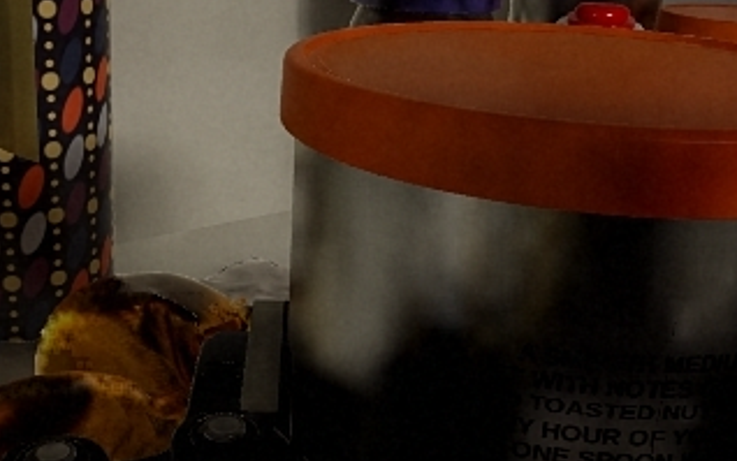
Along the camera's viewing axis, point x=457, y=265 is 10.5 cm out.
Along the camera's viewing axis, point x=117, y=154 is 44.3 cm out.
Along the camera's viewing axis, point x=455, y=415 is 11.0 cm out.
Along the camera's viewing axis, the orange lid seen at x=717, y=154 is 9.5 cm out.
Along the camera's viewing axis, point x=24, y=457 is 10.3 cm out.
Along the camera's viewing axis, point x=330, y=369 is 12.1 cm out.
